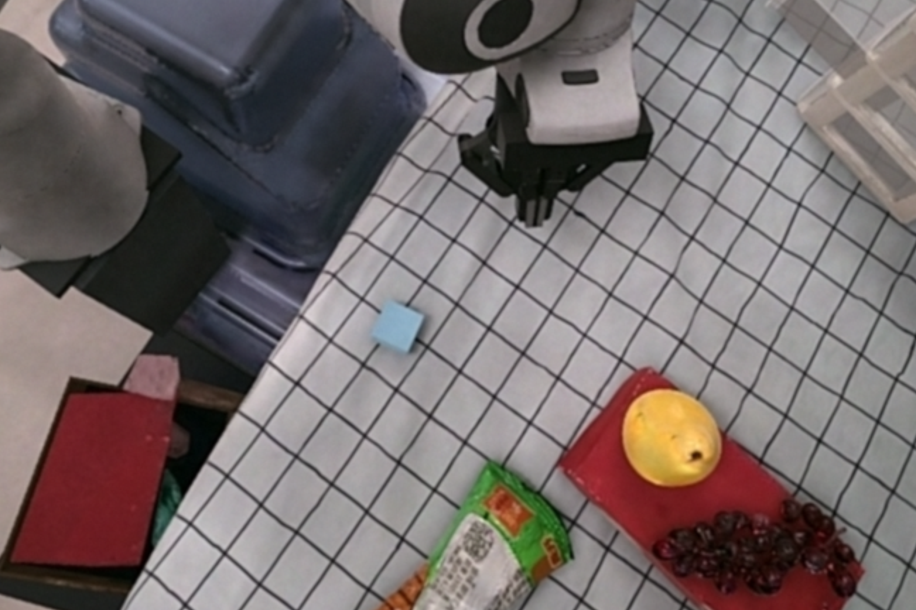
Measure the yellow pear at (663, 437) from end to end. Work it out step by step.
Physical span ≈ 7.5 cm
Edge pixels: (623, 437), (720, 437)
Apparent span = 720 - 623 = 97 px
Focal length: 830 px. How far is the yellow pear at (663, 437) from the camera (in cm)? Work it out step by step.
Distance = focal length * physical span / apparent span = 830 * 7.5 / 97 = 64.2 cm
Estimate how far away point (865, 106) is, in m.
0.79
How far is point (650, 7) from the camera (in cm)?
88.3
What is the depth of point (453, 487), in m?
0.72
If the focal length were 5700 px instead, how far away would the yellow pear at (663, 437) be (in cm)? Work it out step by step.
Distance = focal length * physical span / apparent span = 5700 * 7.5 / 97 = 440.7 cm
